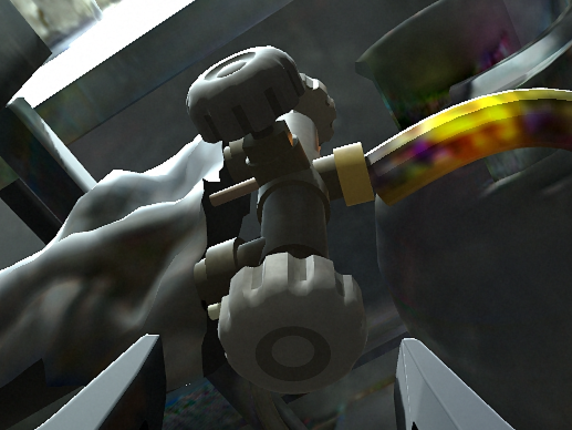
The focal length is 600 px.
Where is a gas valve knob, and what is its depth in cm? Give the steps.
Pixel: (276, 311)
Edge pixels: (219, 318), (368, 329)
Size in the image = √((368 - 219)² + (329 - 318)²) = 149 px
Physical size ≈ 2.8 cm
Distance = focal length · physical size / size in the image = 600 · 2.8 / 149 = 11.3 cm
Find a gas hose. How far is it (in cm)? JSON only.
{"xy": [485, 133], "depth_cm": 15.2}
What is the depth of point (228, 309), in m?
0.115
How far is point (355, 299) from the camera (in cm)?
11.1
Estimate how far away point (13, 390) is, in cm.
15.2
